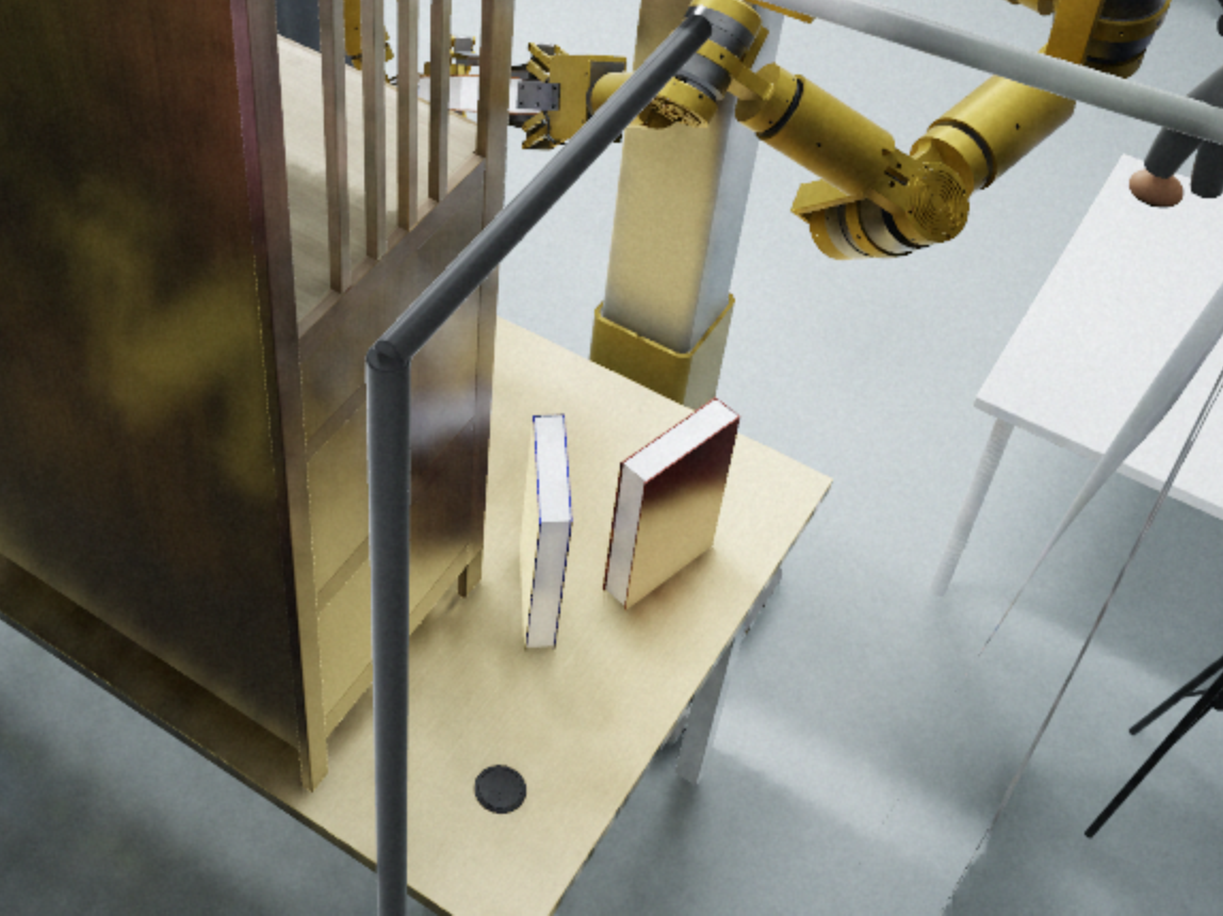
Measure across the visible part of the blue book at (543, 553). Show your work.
Real span ≈ 29.3 cm
Opposite edges: (534, 647), (558, 413)
Span in the image = √((558 − 534)² + (647 − 413)²) = 235 px
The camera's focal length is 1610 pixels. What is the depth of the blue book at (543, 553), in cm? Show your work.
Depth = focal length × real span ÷ span in the image = 1610 × 29.3 ÷ 235 = 200.7 cm
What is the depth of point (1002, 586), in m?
2.911
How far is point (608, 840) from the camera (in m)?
2.562
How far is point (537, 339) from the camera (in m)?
2.319
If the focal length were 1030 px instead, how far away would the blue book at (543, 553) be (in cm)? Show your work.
Depth = focal length × real span ÷ span in the image = 1030 × 29.3 ÷ 235 = 128.4 cm
